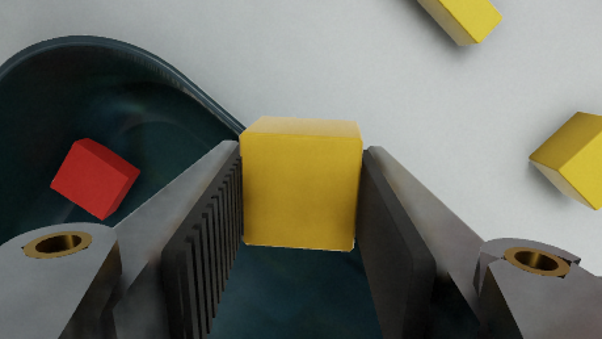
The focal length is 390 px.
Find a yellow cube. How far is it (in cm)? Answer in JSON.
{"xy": [312, 175], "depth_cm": 9.5}
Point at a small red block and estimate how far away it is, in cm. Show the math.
Pixel: (99, 189)
Edges: (77, 203), (111, 150)
Size in the image = √((111 - 77)² + (203 - 150)²) = 63 px
Actual size ≈ 3.0 cm
Depth = focal length · actual size / size in the image = 390 · 3.0 / 63 = 18.6 cm
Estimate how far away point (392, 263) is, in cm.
6.2
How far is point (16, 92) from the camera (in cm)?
14.3
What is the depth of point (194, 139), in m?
0.191
